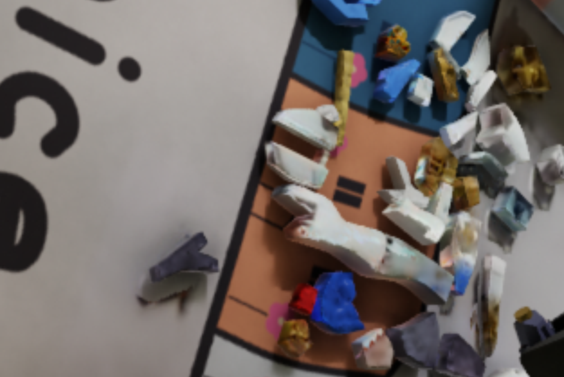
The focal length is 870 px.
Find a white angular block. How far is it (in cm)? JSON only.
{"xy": [424, 228], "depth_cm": 31.7}
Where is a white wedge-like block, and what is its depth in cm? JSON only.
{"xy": [282, 156], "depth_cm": 28.9}
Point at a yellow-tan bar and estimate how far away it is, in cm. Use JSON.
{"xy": [343, 71], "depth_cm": 30.8}
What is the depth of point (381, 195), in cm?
31.7
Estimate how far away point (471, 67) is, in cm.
34.3
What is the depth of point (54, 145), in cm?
25.5
